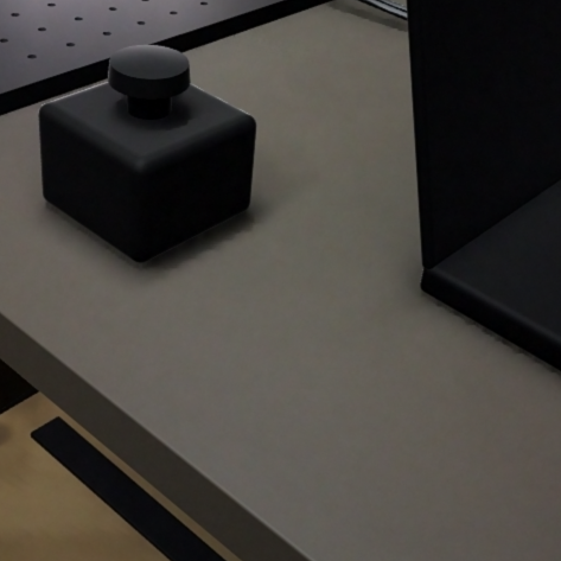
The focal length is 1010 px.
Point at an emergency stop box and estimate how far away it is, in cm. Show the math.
Location: (131, 151)
Endpoints: (76, 92), (220, 223)
Span in the image = √((220 - 76)² + (223 - 92)²) = 195 px
Real span ≈ 9.7 cm
Depth = focal length × real span / span in the image = 1010 × 9.7 / 195 = 50.2 cm
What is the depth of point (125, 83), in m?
0.474
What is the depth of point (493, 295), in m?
0.468
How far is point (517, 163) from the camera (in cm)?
52.4
